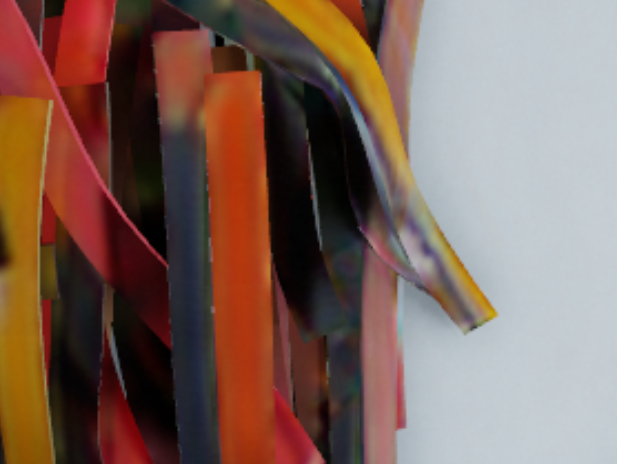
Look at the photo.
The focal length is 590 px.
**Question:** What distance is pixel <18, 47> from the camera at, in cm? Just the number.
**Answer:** 8.6

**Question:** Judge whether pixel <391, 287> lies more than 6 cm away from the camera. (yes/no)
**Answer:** yes

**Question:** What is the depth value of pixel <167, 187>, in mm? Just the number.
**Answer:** 91

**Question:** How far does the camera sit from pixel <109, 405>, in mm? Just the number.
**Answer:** 100

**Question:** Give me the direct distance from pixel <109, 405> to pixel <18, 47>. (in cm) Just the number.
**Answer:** 6.5

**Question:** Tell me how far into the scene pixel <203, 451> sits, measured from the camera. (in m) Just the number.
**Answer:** 0.095

